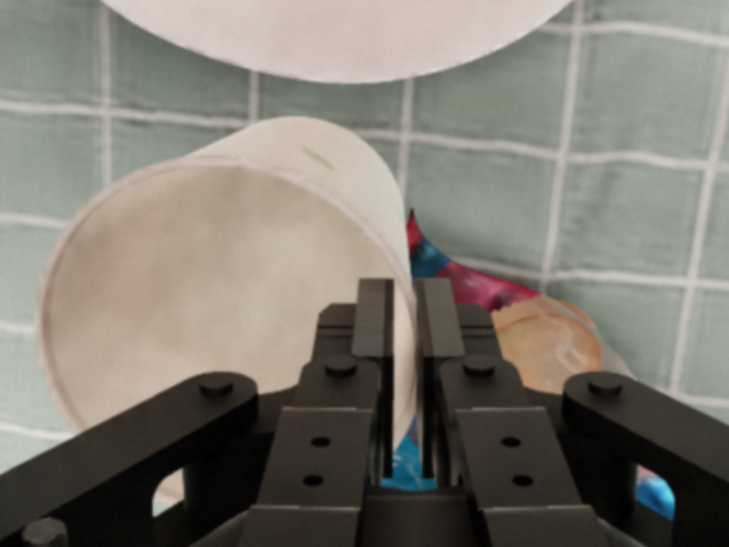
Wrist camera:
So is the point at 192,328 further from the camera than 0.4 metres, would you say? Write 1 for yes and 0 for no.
0
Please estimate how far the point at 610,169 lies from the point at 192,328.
about 0.146 metres
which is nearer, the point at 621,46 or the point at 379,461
the point at 379,461
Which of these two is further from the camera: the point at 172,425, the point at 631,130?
the point at 631,130
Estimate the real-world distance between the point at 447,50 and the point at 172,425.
about 0.181 metres
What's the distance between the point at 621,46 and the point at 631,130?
about 0.025 metres
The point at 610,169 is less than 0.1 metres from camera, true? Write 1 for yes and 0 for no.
0
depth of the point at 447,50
about 0.312 metres
